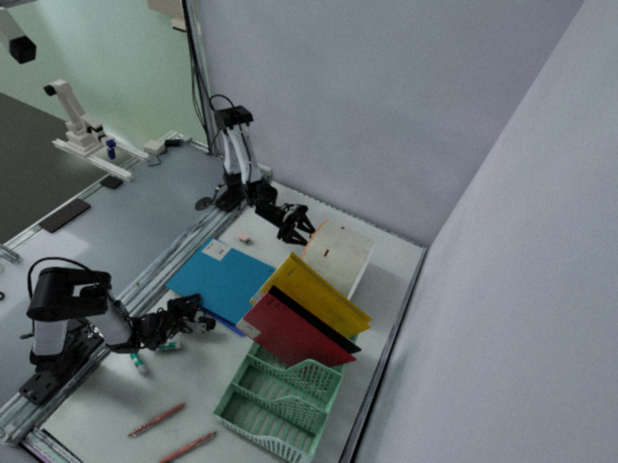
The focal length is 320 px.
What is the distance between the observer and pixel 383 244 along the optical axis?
1.288 m

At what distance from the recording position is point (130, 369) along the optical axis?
3.028 ft

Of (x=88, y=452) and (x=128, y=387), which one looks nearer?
(x=88, y=452)

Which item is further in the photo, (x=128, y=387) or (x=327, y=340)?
(x=128, y=387)

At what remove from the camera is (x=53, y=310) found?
2.034 ft

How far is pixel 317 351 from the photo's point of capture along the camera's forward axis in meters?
0.744

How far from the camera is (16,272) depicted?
1079 millimetres

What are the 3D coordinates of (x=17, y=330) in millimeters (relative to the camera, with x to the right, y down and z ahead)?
(-862, 294, 959)

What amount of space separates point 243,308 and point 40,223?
851 mm

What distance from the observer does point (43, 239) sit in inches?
46.04

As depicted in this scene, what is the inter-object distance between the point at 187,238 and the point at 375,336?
759 mm

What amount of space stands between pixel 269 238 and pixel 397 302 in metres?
0.526

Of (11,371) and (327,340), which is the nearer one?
(327,340)

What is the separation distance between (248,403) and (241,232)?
0.591m

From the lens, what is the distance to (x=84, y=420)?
83.6 cm

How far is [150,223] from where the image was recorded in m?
1.256

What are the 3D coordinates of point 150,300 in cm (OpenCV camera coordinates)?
(-52.4, 22.7, 106.9)
